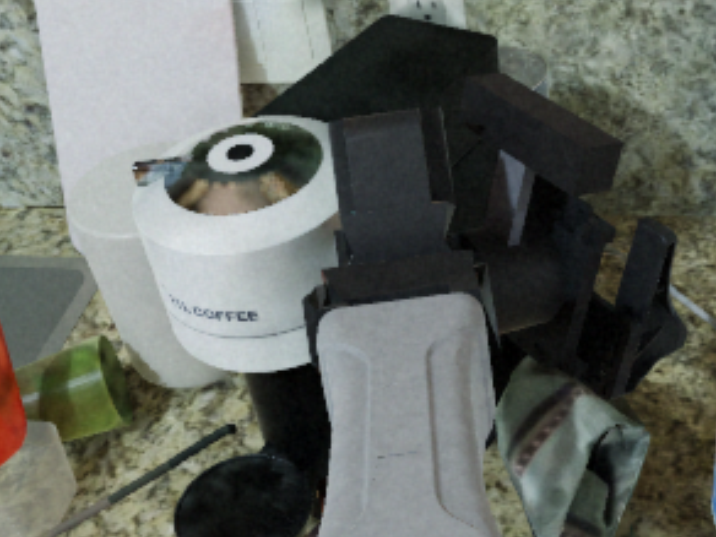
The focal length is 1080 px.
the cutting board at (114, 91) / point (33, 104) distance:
0.136 meters
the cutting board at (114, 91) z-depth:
1.029 meters
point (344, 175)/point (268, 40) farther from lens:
Point (268, 40)
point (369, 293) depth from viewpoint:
0.443 meters
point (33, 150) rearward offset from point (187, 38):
0.174 meters
